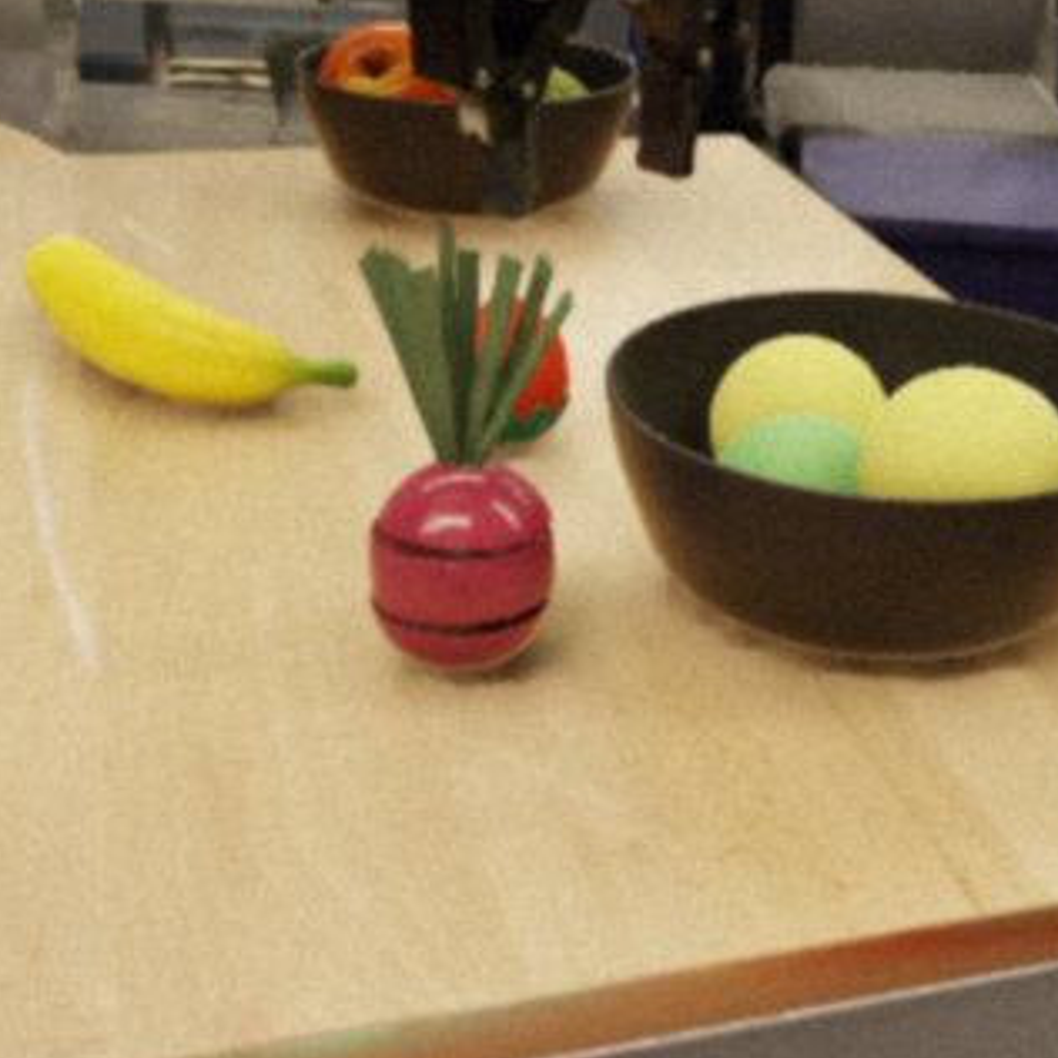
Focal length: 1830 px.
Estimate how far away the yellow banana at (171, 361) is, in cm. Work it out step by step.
Physical span: about 3.6 cm
Opposite edges: (157, 394), (198, 305)
Span in the image = sqrt((198 - 157)^2 + (394 - 305)^2) = 98 px
Depth = focal length * physical span / span in the image = 1830 * 3.6 / 98 = 67.2 cm
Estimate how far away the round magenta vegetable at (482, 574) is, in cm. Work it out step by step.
Physical span: about 5.1 cm
Opposite edges: (368, 568), (555, 579)
Span in the image = sqrt((555 - 368)^2 + (579 - 568)^2) = 187 px
Depth = focal length * physical span / span in the image = 1830 * 5.1 / 187 = 49.9 cm
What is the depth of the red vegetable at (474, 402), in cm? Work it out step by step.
Physical span: about 8.0 cm
Opposite edges: (462, 248), (486, 548)
Span in the image = sqrt((486 - 462)^2 + (548 - 248)^2) = 301 px
Depth = focal length * physical span / span in the image = 1830 * 8.0 / 301 = 48.6 cm
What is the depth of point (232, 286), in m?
0.802
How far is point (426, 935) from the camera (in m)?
0.412
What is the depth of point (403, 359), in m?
0.496
